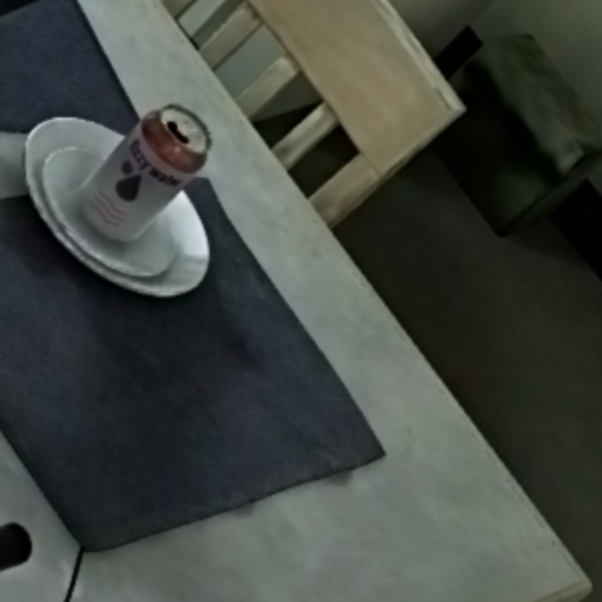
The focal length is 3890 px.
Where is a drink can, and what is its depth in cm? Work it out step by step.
Position in the image: (142, 184)
Endpoints: (93, 228), (197, 115)
Apparent size = sqrt((197 - 93)^2 + (228 - 115)^2) = 154 px
True size: about 13.1 cm
Depth = focal length * true size / apparent size = 3890 * 13.1 / 154 = 330.9 cm
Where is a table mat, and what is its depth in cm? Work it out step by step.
Position in the image: (118, 375)
Endpoints: (25, 195), (232, 509)
Apparent size = sqrt((232 - 25)^2 + (509 - 195)^2) = 376 px
True size: about 33.1 cm
Depth = focal length * true size / apparent size = 3890 * 33.1 / 376 = 342.4 cm
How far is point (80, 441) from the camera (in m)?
3.152
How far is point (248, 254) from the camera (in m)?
3.481
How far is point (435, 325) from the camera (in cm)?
508.0
